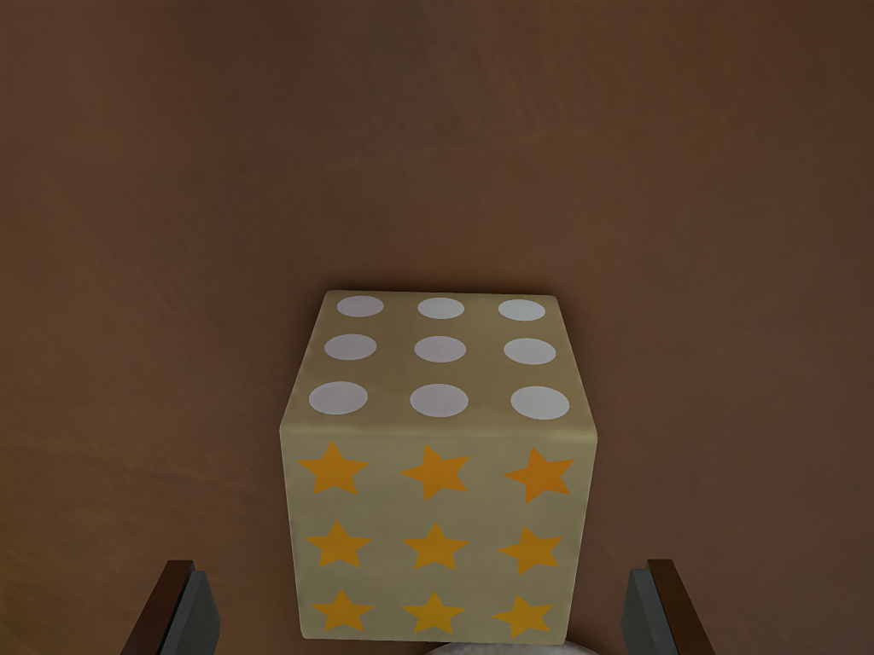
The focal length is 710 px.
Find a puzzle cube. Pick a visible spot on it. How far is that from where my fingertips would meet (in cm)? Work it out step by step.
Where the fingertips would meet: at (420, 596), depth ≈ 12.1 cm
Puzzle cube: at (432, 444), depth ≈ 11.7 cm
Ahead = object depth - fingertip depth = 11.7 - 12.1 = -0.4 cm
Right of the fingertips ≈ 0.2 cm
Down from the fingertips ≈ -2.6 cm
Distance = √(ahead² + right² + down²) = √((-0.4)² + 0.2² + (-2.6)²) = 2.6 cm
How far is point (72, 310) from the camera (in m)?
0.166
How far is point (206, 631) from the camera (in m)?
0.117
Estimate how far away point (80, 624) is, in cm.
21.9
